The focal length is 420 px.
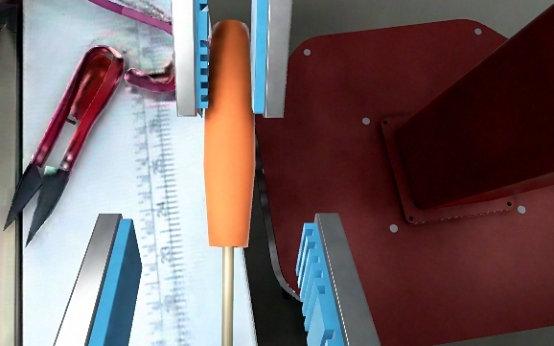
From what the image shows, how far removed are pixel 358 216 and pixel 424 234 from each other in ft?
0.334

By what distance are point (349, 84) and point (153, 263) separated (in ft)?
1.862

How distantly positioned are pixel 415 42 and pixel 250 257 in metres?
0.548

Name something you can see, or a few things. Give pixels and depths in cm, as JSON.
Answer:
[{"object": "orange screwdriver", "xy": [227, 122], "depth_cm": 12.6}, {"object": "red thread snips", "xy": [108, 73], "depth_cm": 24.0}]

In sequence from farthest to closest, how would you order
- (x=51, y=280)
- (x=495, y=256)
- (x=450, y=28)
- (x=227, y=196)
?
(x=450, y=28) > (x=495, y=256) > (x=51, y=280) > (x=227, y=196)

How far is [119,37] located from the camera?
255mm

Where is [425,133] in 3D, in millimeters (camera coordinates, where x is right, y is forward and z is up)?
(202, 611, 57)

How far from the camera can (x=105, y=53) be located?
0.815 feet

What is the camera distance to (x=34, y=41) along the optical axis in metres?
0.246

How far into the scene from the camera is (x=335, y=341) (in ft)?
0.287

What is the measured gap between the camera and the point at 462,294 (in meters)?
0.671

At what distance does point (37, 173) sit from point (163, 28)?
11.3cm

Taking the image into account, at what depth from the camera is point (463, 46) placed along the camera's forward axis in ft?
2.530

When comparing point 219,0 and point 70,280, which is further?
point 219,0

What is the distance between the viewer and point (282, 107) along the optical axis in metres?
0.125

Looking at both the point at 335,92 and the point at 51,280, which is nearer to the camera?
the point at 51,280

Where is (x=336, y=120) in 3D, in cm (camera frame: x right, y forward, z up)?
(9.5, 70.7, 8.9)

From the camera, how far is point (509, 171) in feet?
1.531
